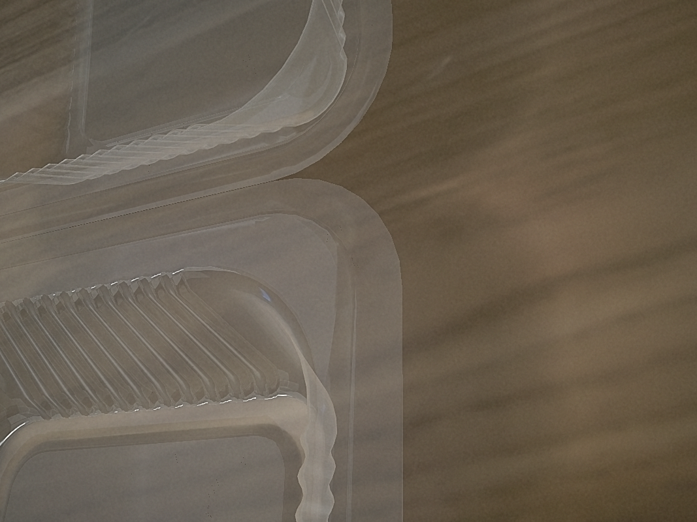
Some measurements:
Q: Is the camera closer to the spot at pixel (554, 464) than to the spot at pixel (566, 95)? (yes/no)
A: yes
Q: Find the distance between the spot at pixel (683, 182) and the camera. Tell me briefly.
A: That's 12.3 cm.
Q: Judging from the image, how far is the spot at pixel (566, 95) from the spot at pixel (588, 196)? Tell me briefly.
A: Close to 2.4 cm.
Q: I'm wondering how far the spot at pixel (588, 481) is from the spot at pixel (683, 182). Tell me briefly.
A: 5.5 cm or so.
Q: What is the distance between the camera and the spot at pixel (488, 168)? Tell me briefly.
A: Around 14.1 cm.
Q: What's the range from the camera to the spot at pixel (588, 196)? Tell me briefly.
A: Maybe 12.9 cm.
